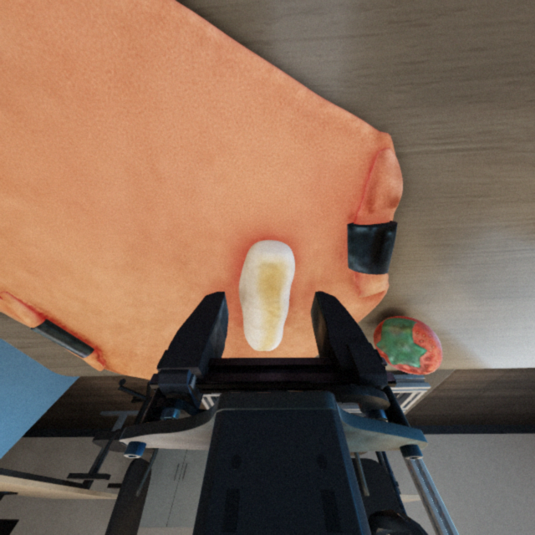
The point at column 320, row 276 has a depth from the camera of 0.124 metres.
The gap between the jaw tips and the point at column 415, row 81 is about 0.121 metres.
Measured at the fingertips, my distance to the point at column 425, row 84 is 0.122 metres.
